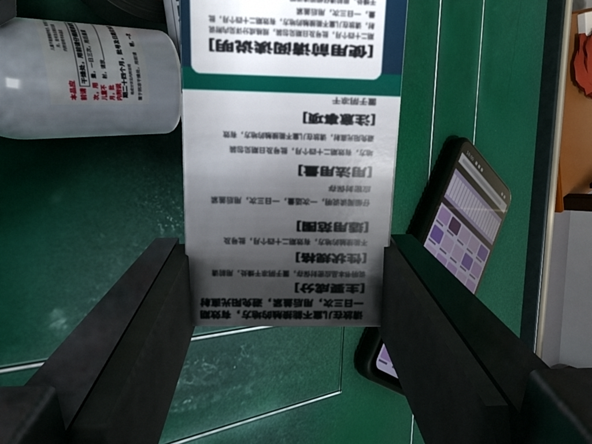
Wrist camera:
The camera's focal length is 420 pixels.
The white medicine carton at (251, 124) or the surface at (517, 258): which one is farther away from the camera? Between the white medicine carton at (251, 124) and the surface at (517, 258), the one lying at greater depth is the surface at (517, 258).
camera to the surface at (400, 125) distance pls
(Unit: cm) The surface at (400, 125) appears at a camera distance of 24.8 centimetres.
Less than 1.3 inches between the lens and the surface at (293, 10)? no
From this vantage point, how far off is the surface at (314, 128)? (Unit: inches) The distance from the camera to the surface at (314, 128) is 2.6 inches.
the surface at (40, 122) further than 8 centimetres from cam yes
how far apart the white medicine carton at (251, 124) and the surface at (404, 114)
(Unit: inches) The surface at (404, 114) lies at a distance from the white medicine carton at (251, 124) of about 8.0 inches.
